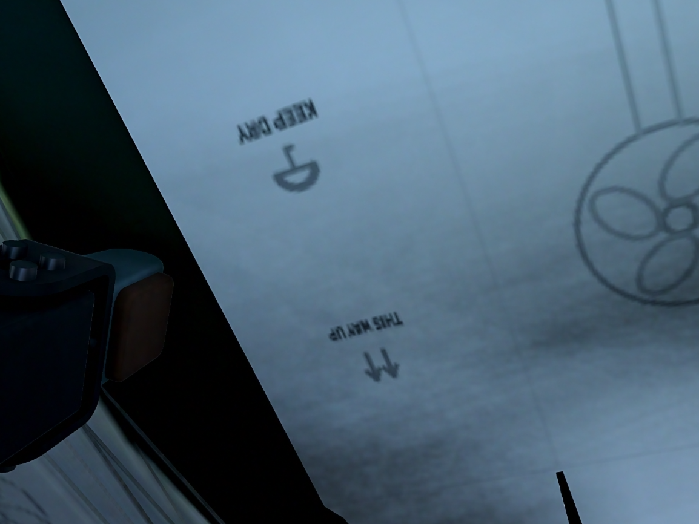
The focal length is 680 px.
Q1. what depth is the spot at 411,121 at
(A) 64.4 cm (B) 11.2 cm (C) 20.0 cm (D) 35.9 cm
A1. B

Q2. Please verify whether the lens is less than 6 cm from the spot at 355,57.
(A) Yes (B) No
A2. B

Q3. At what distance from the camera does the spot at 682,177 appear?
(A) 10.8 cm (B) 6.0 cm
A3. A

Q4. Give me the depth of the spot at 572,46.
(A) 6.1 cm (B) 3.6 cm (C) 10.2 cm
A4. C

